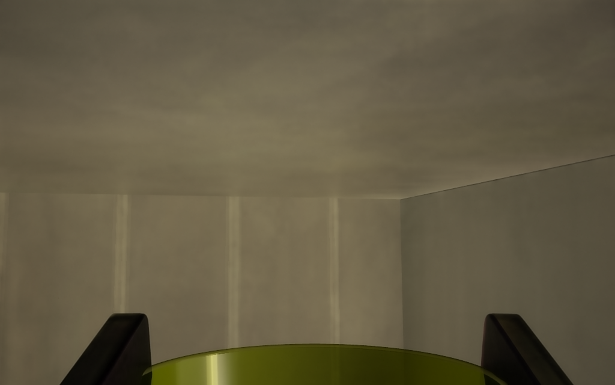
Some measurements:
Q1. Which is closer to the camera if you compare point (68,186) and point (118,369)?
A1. Point (118,369)

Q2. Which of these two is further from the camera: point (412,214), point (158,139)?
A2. Point (412,214)

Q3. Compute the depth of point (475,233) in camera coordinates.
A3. 26.6 centimeters

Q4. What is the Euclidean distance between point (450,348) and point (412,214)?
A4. 8.5 centimeters

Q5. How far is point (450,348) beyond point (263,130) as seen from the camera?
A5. 14.7 centimeters

